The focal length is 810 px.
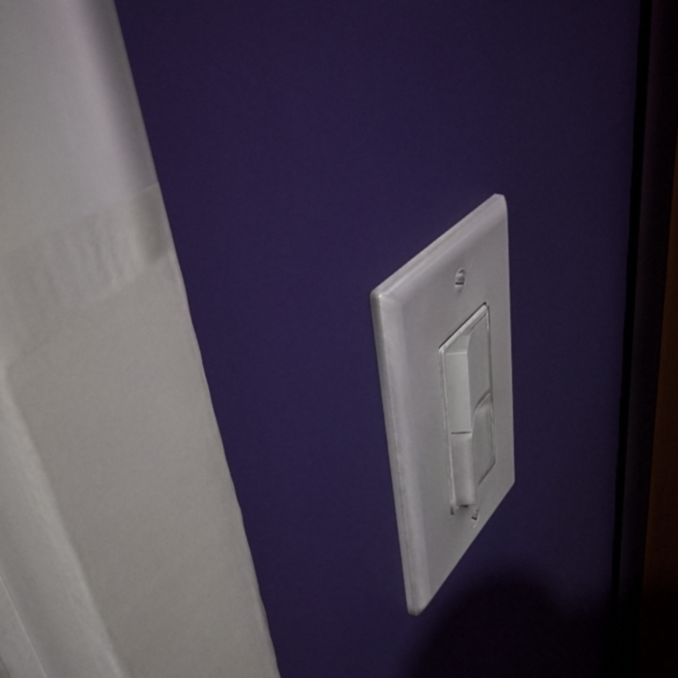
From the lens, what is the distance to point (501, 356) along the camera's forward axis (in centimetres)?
29.1

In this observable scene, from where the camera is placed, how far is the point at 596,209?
368 mm

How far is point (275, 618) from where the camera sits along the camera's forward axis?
21.4cm

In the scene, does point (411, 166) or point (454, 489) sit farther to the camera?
point (454, 489)

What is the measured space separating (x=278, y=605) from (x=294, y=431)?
4.8 cm

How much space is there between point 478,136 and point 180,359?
0.154 m

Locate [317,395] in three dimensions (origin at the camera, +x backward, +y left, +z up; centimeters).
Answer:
(-21.1, 0.6, -1.4)

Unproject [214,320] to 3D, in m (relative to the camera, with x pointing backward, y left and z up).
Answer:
(-0.173, 0.027, 0.004)

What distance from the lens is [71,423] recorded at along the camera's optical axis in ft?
0.404

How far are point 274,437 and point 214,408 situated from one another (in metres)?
0.025

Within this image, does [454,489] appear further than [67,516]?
Yes

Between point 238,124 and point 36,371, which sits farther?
point 238,124

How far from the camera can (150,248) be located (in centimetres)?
13.0

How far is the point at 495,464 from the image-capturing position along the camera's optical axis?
1.006 feet

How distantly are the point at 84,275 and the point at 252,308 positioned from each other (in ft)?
0.213

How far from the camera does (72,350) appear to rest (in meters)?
0.121

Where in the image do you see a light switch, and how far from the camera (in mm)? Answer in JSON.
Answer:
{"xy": [404, 345], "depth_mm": 231}

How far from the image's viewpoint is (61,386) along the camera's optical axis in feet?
0.395
